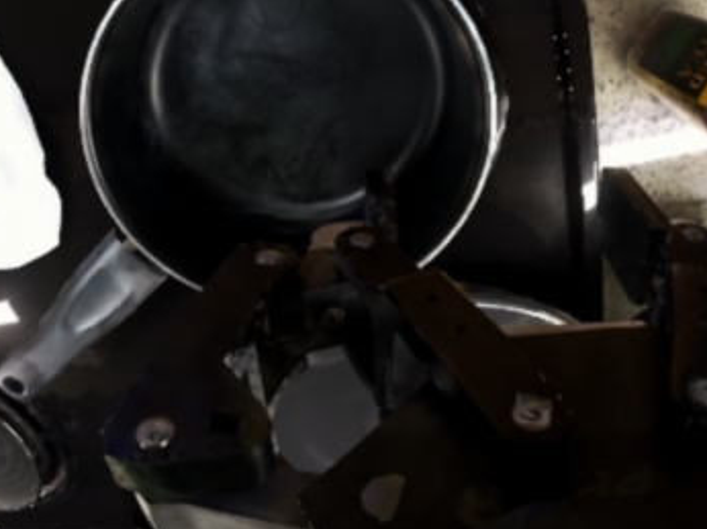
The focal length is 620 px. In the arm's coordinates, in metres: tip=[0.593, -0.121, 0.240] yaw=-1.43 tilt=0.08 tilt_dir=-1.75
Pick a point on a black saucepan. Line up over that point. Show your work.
Black saucepan: pixel (236, 15)
Spot straight below the gripper: (413, 47)
Error right in the image ≈ -0.099 m
Error up in the image ≈ 0.022 m
Image right, in the arm's axes = (cos(yaw), sin(yaw)) = (cos(-1.43), sin(-1.43)) = (0.140, -0.990)
Image up, in the arm's axes = (-sin(yaw), cos(yaw)) = (0.990, 0.140)
Move = error right * image right + error up * image up = -0.099 * (0.140, -0.990) + 0.022 * (0.990, 0.140) = (0.008, 0.101) m
Target = tip + move = (0.593, -0.121) + (0.008, 0.101) = (0.601, -0.020) m
Length of the move = sqrt(0.008^2 + 0.101^2) = 0.101 m
Lined up to begin with (within 0.02 m)? 0.101 >= 0.02, so no
